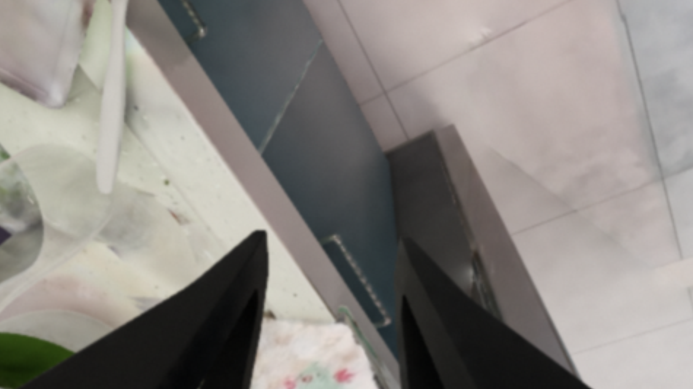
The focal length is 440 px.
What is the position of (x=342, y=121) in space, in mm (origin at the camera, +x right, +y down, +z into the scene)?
(-9, -148, 897)

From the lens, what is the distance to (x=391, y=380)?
0.428 m

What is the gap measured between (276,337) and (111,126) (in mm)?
209

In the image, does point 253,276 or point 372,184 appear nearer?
point 253,276

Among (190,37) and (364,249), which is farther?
(364,249)

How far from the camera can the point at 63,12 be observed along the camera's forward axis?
25.8 cm

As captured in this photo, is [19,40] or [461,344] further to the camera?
[19,40]

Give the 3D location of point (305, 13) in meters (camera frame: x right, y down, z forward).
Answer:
(-0.095, -0.419, 1.017)

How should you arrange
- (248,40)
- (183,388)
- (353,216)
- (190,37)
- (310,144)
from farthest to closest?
(353,216), (310,144), (248,40), (190,37), (183,388)

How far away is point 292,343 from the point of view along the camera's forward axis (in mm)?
370

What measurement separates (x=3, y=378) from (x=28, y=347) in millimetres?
44

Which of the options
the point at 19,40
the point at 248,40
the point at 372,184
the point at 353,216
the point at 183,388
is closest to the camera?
the point at 183,388

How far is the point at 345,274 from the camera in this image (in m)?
0.544

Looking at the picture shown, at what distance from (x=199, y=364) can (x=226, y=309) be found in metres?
0.013

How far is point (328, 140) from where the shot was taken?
738 millimetres

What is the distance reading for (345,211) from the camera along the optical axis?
0.653m

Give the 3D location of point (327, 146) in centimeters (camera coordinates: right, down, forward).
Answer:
(-3.1, -7.8, 71.4)

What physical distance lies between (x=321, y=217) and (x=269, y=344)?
0.205 m

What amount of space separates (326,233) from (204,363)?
0.474 m

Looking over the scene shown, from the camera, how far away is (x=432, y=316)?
76 mm

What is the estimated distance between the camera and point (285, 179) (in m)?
0.492

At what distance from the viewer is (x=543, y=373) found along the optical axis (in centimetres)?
5.8

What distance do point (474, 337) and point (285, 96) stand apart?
0.582m
